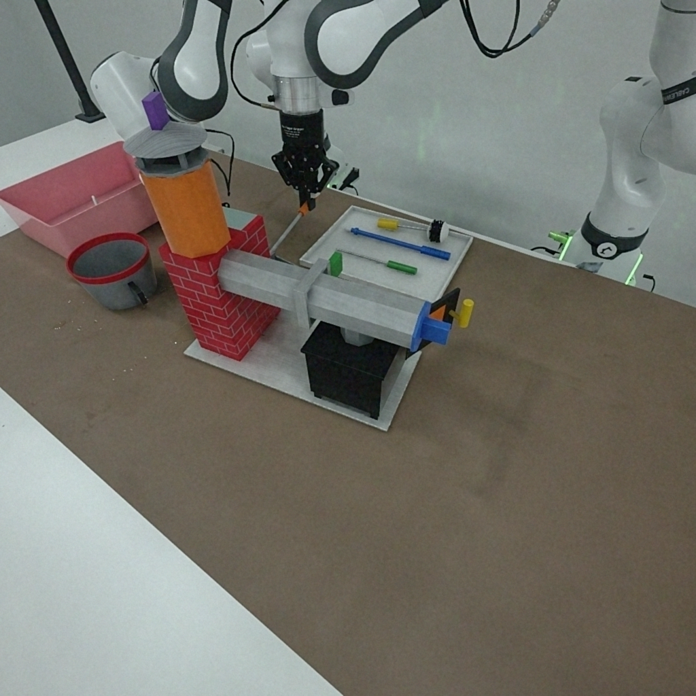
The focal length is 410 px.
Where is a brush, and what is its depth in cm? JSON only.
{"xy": [440, 231], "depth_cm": 86.2}
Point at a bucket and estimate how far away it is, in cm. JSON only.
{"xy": [117, 275], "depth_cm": 70.9}
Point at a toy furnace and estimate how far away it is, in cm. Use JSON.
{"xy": [251, 325], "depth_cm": 67.6}
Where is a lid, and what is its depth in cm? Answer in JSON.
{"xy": [179, 150], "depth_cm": 43.9}
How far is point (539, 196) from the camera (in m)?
1.335
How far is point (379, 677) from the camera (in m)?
0.412
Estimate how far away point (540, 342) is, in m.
0.697
